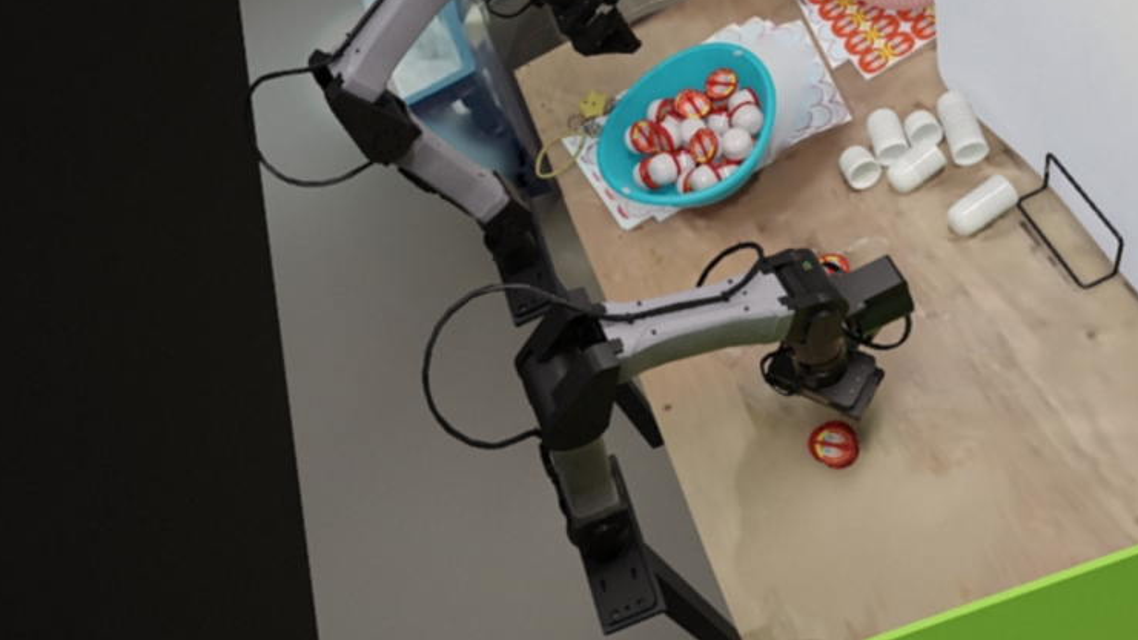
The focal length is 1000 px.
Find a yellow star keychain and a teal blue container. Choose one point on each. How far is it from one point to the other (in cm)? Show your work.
Yellow star keychain: at (587, 105), depth ≈ 159.1 cm
Teal blue container: at (674, 69), depth ≈ 148.6 cm
Gap in the image plane ≈ 13.6 cm
Depth gap = 159.1 - 148.6 = 10.5 cm
Total distance = √(gap in the image plane² + depth gap²) = √(13.6² + 10.5²) = 17.2 cm
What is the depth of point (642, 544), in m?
1.220
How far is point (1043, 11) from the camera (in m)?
1.071
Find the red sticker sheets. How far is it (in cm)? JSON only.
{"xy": [846, 32], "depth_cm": 150.7}
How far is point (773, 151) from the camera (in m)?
1.446
